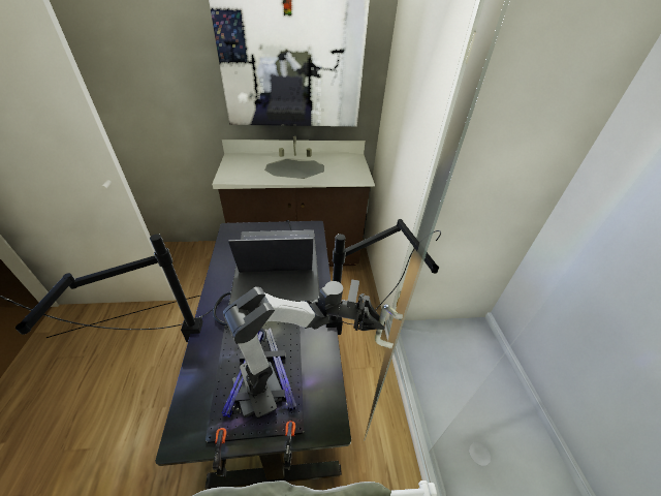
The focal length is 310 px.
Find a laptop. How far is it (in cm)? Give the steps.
Pixel: (272, 255)
Edges: (232, 254), (312, 251)
Apparent size = √((312 − 232)² + (254 − 251)²) = 80 px
Real size ≈ 32.9 cm
Distance from the camera = focal length × real size / apparent size = 310 × 32.9 / 80 = 127.5 cm
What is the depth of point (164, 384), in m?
1.859
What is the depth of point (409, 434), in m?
1.714
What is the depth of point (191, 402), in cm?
106.7
